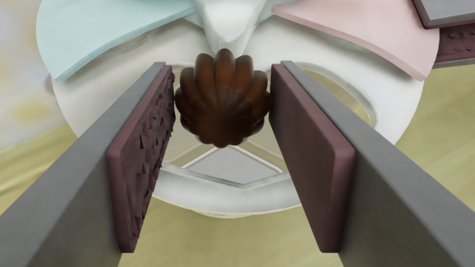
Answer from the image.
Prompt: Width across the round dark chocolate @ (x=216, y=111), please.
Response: 0.026 metres

